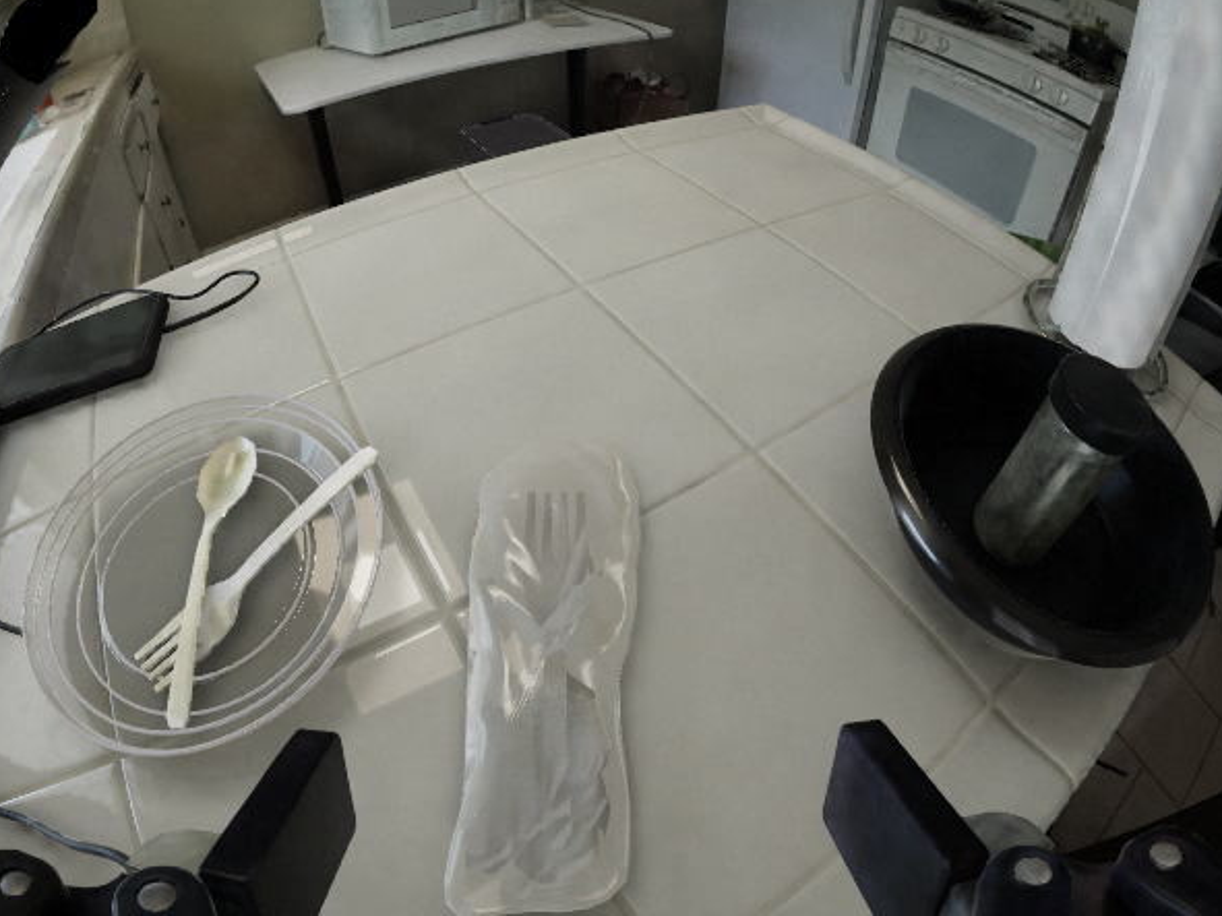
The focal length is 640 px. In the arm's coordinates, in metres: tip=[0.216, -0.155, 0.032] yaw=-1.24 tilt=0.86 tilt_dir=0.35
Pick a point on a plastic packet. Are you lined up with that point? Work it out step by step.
Plastic packet: pixel (542, 826)
Where the gripper would land, going straight down: (589, 822)
Offset right in the picture: about -0.014 m
Offset up in the picture: about -0.001 m
Picture right, in the arm's axes = (cos(yaw), sin(yaw)) = (cos(-1.24), sin(-1.24)) = (0.325, -0.946)
Picture up, in the arm's axes = (-sin(yaw), cos(yaw)) = (0.946, 0.325)
Move = offset right * picture right + offset up * picture up = -0.014 * (0.325, -0.946) + (-0.001) * (0.946, 0.325) = (-0.005, 0.013) m
Target = tip + move = (0.216, -0.155) + (-0.005, 0.013) = (0.211, -0.142) m
Length of the move = sqrt((-0.005)^2 + 0.013^2) = 0.014 m
Lined up (within 0.02 m)? 0.014 < 0.02, so yes
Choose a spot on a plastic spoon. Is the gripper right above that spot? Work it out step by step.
Plastic spoon: pixel (216, 474)
Where the gripper would land, going straight down: (589, 822)
Offset right in the picture: about -0.175 m
Offset up in the picture: about 0.143 m
Picture right, in the arm's axes = (cos(yaw), sin(yaw)) = (cos(-1.24), sin(-1.24)) = (0.325, -0.946)
Picture up, in the arm's axes = (-sin(yaw), cos(yaw)) = (0.946, 0.325)
Move = offset right * picture right + offset up * picture up = -0.175 * (0.325, -0.946) + 0.143 * (0.946, 0.325) = (0.078, 0.212) m
Target = tip + move = (0.216, -0.155) + (0.078, 0.212) = (0.294, 0.057) m
Length of the move = sqrt(0.078^2 + 0.212^2) = 0.226 m
Lined up (within 0.02 m)? 0.226 >= 0.02, so no
